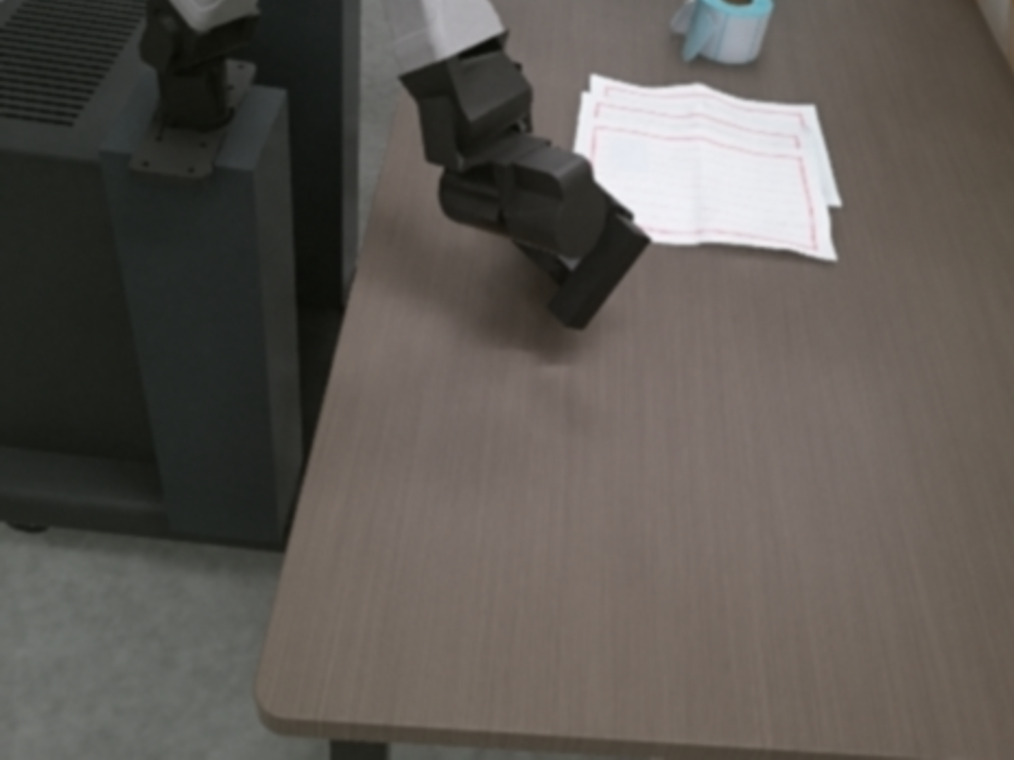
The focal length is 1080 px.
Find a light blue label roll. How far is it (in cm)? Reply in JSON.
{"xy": [720, 3], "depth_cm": 122.4}
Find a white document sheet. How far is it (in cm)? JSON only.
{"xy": [639, 173], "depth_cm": 105.3}
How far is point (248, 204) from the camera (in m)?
1.022
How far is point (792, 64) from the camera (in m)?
1.273
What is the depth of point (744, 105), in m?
1.187
